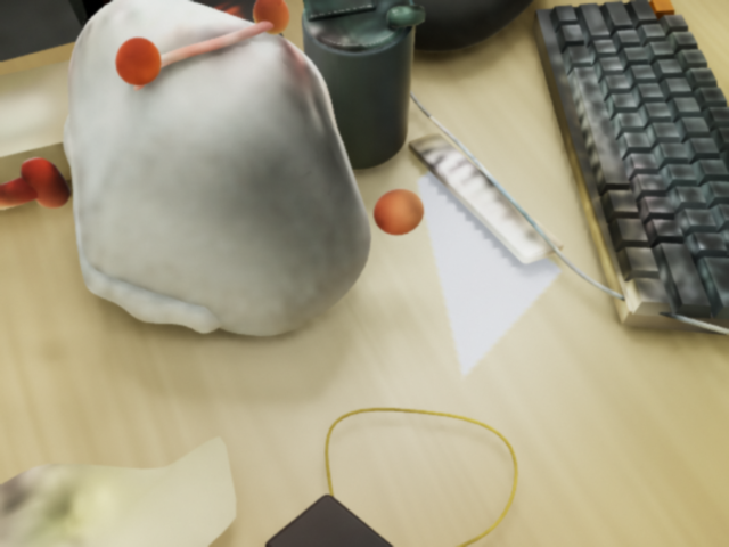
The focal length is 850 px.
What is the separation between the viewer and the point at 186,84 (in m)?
0.461

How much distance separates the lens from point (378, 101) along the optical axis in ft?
2.022

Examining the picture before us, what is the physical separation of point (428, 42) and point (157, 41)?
1.018 feet

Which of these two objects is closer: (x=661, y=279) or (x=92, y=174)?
(x=92, y=174)

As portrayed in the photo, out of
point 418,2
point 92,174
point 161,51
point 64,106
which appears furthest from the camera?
point 418,2

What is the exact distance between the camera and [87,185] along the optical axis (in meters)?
0.509

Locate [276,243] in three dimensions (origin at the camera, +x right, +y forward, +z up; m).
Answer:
(-0.052, 0.501, 0.018)

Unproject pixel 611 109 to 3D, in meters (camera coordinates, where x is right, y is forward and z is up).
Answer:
(0.197, 0.676, 0.131)

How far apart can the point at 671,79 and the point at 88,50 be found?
449mm

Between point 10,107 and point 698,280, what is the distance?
0.527m

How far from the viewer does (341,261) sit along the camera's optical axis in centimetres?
52.0

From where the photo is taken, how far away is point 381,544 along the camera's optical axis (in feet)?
1.661

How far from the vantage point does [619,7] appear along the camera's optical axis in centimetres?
72.8

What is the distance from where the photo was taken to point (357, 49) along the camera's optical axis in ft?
1.883

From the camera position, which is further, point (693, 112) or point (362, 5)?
point (693, 112)

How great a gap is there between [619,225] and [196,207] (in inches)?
12.04

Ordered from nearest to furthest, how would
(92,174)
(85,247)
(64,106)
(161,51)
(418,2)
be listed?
(161,51) < (92,174) < (85,247) < (64,106) < (418,2)

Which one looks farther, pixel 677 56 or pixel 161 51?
pixel 677 56

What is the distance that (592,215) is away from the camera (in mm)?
640

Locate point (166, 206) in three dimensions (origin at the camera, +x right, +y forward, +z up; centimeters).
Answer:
(-11.5, 49.1, 3.9)

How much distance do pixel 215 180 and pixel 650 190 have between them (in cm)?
33.1

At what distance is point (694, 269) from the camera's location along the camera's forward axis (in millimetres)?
588

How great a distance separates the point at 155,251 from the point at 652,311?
335 millimetres
